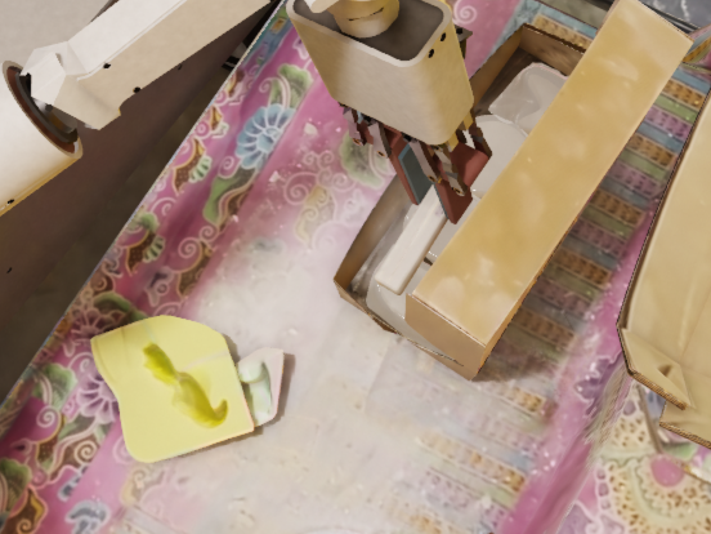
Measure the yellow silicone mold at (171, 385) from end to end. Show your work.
Real size ≈ 9.1 cm
Edge pixels: (149, 317), (194, 451)
Size in pixels = √((194 - 149)² + (451 - 317)²) = 141 px
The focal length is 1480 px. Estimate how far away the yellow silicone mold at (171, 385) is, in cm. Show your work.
Distance = focal length · real size / size in pixels = 1480 · 9.1 / 141 = 95.5 cm
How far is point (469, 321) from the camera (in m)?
0.817
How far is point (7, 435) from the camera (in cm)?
94.3
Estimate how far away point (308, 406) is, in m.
0.950
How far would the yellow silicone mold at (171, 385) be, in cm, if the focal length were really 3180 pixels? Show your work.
Distance = focal length · real size / size in pixels = 3180 · 9.1 / 141 = 205.2 cm
